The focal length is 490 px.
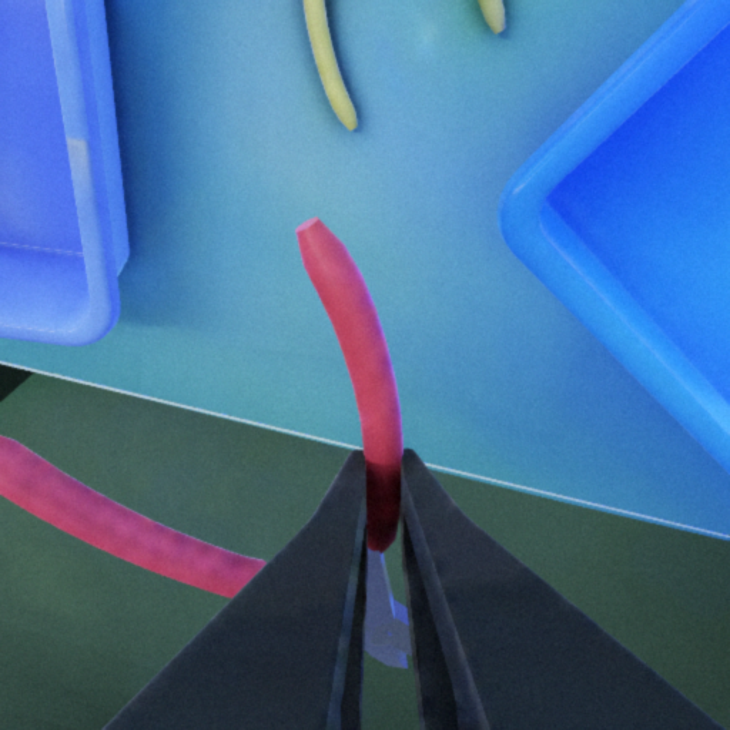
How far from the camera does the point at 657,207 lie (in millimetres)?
235

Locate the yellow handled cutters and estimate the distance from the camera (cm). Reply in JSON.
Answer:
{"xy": [337, 100], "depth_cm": 21.0}

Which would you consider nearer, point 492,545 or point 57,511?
point 492,545

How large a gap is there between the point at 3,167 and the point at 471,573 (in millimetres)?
279

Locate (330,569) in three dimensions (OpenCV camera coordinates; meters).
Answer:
(-0.004, 0.026, 0.062)

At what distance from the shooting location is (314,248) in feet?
0.257

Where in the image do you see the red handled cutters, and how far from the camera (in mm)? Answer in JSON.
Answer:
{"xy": [321, 265], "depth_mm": 79}

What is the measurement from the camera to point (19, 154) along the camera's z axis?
0.753 feet

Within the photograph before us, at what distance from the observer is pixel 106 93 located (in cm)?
20.6

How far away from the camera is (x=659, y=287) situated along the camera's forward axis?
256 mm

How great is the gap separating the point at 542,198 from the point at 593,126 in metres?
0.024

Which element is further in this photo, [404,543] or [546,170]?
[546,170]

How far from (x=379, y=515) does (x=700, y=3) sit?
161mm

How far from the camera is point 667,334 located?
0.266 meters

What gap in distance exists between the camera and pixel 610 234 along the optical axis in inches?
9.54

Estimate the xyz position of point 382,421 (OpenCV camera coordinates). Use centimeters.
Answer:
(0.3, 1.1, 9.4)

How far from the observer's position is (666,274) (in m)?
0.253

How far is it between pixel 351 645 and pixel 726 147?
0.850 feet

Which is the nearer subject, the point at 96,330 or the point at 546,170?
the point at 546,170
